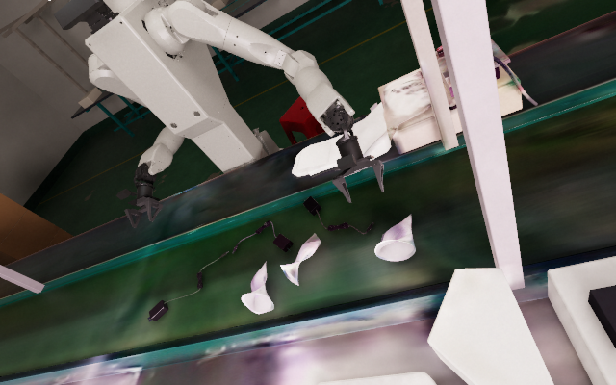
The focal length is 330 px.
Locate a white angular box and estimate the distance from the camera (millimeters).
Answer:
(486, 307), 581 millimeters

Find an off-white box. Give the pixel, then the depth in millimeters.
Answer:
(423, 125), 984 millimeters

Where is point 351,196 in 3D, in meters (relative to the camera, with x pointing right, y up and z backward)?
(0.141, -0.014, -1.070)

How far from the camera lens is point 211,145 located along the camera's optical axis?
148.1 centimetres

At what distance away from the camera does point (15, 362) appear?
4.601 ft

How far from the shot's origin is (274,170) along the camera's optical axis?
1.36 meters

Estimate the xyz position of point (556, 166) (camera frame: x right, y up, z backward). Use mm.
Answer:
(601, 64, -804)

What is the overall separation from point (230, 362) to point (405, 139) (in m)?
0.81

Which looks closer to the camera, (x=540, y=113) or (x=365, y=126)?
(x=540, y=113)

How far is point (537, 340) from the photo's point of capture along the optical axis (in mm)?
605

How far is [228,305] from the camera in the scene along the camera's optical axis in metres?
1.03

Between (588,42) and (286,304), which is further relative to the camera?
(588,42)

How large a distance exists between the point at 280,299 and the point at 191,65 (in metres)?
0.96

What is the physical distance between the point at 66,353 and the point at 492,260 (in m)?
1.50

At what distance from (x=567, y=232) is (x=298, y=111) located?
172.5 cm

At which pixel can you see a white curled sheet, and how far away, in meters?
[405,248], 0.821 meters

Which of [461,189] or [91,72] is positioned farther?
[91,72]

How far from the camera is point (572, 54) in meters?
0.99

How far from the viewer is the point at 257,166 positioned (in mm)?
1447

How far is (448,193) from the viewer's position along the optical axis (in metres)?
0.90
